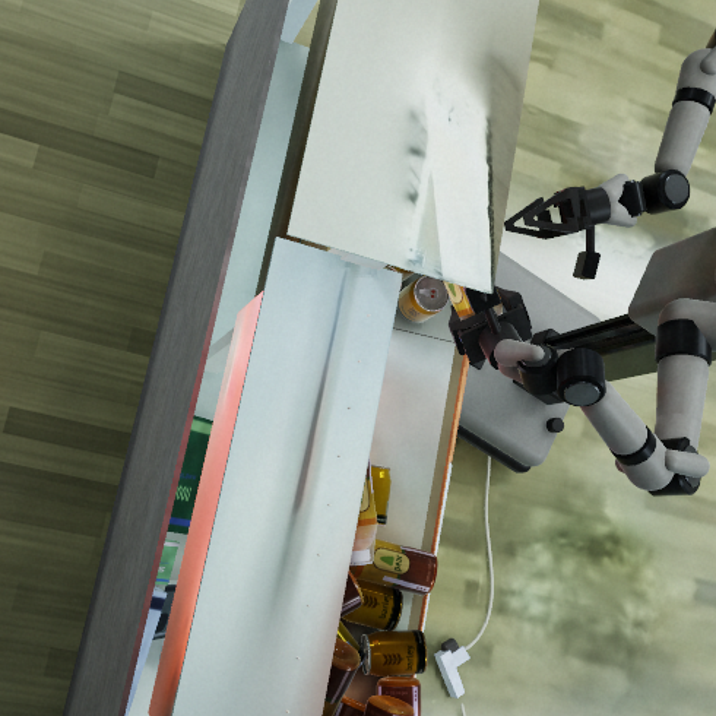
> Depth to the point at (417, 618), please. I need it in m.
Roughly 1.52 meters
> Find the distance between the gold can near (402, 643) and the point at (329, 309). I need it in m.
Roughly 0.56 meters
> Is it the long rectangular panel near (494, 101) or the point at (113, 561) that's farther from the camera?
The point at (113, 561)
